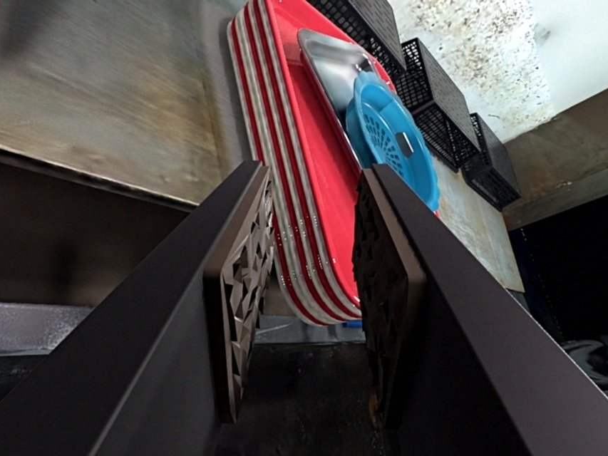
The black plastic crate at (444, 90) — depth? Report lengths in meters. Approximately 1.013 m
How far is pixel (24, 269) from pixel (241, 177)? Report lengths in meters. Approximately 0.459 m
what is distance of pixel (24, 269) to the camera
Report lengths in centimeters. Approximately 40.4 cm
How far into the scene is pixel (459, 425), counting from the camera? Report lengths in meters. Approximately 0.029 m
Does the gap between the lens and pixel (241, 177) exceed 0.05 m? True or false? True
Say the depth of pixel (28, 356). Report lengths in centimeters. Approximately 83.8 cm
